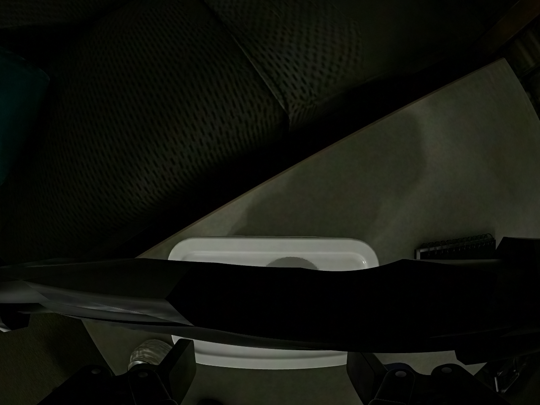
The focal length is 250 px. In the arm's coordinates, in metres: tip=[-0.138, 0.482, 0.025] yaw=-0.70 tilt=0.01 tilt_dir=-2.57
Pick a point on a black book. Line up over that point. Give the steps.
Black book: pixel (472, 249)
Spot straight below the gripper: (271, 325)
Offset right in the picture ≈ 0.328 m
Offset up in the picture ≈ 0.019 m
Picture right, in the arm's axes = (cos(yaw), sin(yaw)) = (cos(-0.70), sin(-0.70)) = (0.765, -0.644)
Picture up, in the arm's axes = (-sin(yaw), cos(yaw)) = (0.644, 0.765)
Move = offset right × picture right + offset up × picture up = 0.328 × (0.765, -0.644) + 0.019 × (0.644, 0.765) = (0.263, -0.197) m
Target = tip + move = (-0.138, 0.482) + (0.263, -0.197) = (0.125, 0.285) m
Distance to move = √(0.263² + (-0.197)²) = 0.329 m
Already lined up (within 0.02 m)? 0.329 ≥ 0.02, so no
